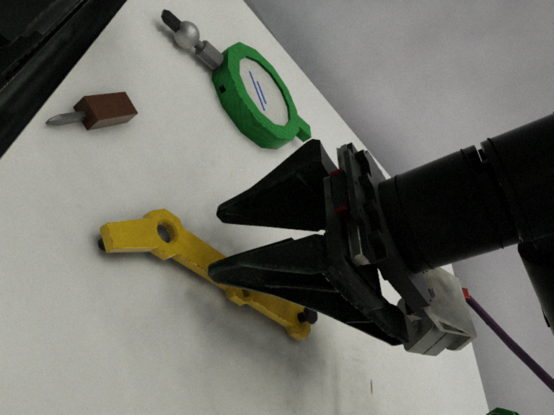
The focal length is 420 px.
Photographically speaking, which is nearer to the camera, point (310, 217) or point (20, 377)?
point (20, 377)

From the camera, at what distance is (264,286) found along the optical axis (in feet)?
0.800

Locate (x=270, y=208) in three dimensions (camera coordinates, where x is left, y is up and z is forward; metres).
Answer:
(0.004, -0.001, 0.268)

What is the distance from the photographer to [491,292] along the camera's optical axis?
757 mm

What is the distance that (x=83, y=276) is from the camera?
20.8 cm

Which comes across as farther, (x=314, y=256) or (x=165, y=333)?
(x=165, y=333)

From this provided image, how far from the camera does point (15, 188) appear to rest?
0.199m

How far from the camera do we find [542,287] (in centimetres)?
21.9

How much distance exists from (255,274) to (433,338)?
13.3cm

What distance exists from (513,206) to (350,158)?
0.270ft

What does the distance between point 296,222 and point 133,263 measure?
10.6cm

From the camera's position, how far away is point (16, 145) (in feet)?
0.685

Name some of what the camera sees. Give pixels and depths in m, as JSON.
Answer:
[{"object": "bezel", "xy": [270, 137], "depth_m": 0.391}, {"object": "brown block", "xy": [110, 106], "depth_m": 0.251}]

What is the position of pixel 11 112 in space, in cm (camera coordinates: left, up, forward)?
(14.4, 5.2, 22.5)

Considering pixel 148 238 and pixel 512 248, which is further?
pixel 512 248

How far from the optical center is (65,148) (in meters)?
0.230

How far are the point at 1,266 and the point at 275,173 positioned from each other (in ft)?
0.490

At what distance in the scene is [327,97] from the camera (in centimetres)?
65.7
